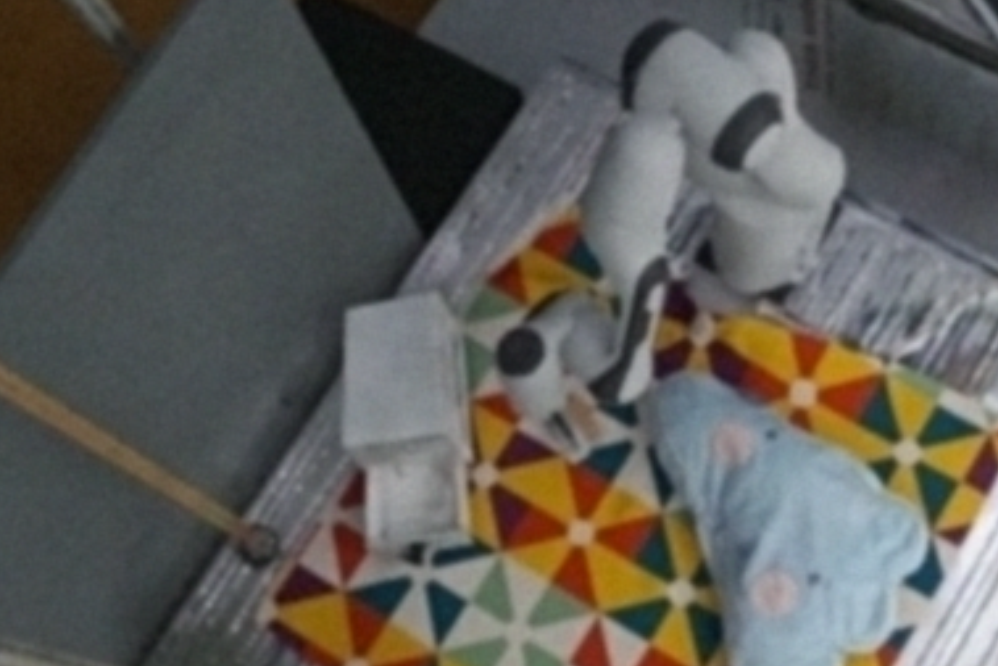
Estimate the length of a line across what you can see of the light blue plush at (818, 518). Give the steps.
Real span ≈ 30.6 cm
Endpoints: (703, 559), (892, 493)
Span in the image = √((892 − 703)² + (559 − 493)²) = 200 px
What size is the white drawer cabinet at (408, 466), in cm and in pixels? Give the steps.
Real span ≈ 41.9 cm
Endpoints: (395, 300), (417, 565)
Span in the image = √((417 − 395)² + (565 − 300)²) = 266 px
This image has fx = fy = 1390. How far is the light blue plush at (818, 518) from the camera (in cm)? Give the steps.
Distance from the camera = focal length × real span / span in the image = 1390 × 30.6 / 200 = 212.7 cm
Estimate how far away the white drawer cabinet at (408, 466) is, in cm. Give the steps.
Distance from the camera = focal length × real span / span in the image = 1390 × 41.9 / 266 = 219.0 cm
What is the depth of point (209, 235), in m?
1.885
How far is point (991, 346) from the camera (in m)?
2.245
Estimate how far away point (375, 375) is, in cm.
215.4
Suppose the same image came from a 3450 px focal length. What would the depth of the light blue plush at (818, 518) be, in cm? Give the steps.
Distance from the camera = focal length × real span / span in the image = 3450 × 30.6 / 200 = 527.9 cm
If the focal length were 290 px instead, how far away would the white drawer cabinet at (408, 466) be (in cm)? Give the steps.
Distance from the camera = focal length × real span / span in the image = 290 × 41.9 / 266 = 45.7 cm
